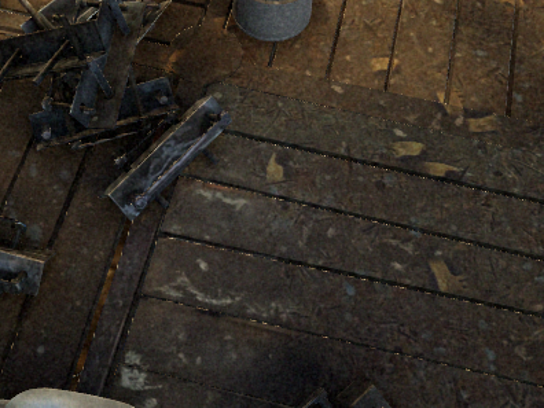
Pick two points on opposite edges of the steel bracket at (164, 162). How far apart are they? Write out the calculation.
Actual span ≈ 13.9 cm
Endpoints: (116, 204), (224, 111)
Span in the image = √((224 − 116)² + (204 − 111)²) = 143 px
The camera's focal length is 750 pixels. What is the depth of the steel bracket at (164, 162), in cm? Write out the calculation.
Depth = focal length × actual span / span in the image = 750 × 13.9 / 143 = 72.9 cm
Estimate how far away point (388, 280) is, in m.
0.693
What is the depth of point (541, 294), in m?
0.682
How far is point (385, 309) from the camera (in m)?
0.679
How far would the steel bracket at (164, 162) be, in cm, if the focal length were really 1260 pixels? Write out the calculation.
Depth = focal length × actual span / span in the image = 1260 × 13.9 / 143 = 122.5 cm
